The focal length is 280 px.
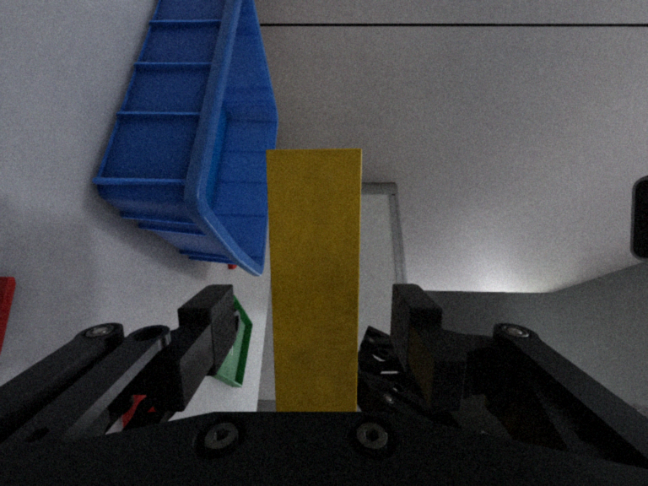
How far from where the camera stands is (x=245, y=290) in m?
0.50

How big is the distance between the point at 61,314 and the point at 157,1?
25.7 cm

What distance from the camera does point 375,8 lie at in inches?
17.61

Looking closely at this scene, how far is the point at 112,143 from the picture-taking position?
0.607 ft

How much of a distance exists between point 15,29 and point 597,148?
1043 millimetres

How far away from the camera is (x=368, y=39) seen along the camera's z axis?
49.0 centimetres

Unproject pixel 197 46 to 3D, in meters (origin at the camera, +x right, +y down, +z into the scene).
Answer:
(-0.098, -0.152, 0.214)

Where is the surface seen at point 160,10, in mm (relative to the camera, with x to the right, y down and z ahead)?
(-137, -194, 232)

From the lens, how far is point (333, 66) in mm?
535

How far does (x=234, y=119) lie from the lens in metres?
0.39

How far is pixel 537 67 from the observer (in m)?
0.53

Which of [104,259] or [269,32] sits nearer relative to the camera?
[104,259]

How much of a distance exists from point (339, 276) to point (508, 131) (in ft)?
2.55

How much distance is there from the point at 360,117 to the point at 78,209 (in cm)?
59.7

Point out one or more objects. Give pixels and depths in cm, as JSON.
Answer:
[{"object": "blue box", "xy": [206, 175], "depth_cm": 16.9}]

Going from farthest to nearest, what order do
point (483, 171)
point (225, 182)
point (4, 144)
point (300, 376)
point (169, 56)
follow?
point (483, 171), point (225, 182), point (169, 56), point (4, 144), point (300, 376)

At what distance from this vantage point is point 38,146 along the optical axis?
14.1cm

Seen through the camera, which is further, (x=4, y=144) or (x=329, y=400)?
(x=4, y=144)
